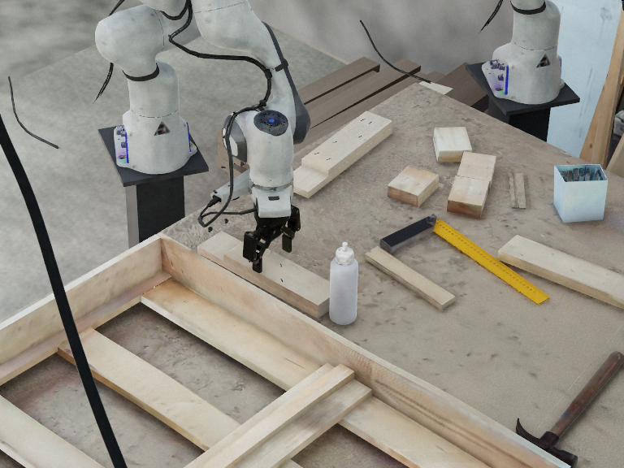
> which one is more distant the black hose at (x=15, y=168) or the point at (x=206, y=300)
the point at (x=206, y=300)
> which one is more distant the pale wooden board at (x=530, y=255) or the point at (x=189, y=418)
the pale wooden board at (x=530, y=255)
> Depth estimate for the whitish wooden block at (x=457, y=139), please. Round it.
3.8 m
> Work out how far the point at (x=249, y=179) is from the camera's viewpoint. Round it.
3.3 m
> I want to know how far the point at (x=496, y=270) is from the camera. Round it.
3.4 m
